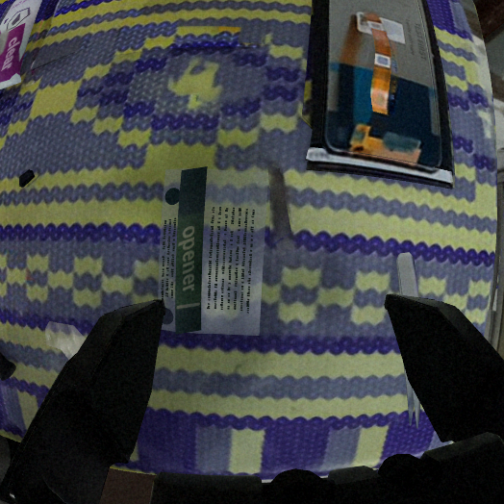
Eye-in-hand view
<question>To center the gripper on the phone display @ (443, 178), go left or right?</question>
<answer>right</answer>
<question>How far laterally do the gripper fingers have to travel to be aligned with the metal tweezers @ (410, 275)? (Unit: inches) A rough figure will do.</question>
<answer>right by 3</answer>
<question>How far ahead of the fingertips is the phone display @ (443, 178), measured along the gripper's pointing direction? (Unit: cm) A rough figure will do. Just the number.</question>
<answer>7</answer>
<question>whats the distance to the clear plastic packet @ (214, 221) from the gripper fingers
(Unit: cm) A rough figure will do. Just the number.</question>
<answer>7</answer>
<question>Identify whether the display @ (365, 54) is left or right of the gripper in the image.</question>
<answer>right</answer>
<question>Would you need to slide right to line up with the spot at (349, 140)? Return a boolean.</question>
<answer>True</answer>
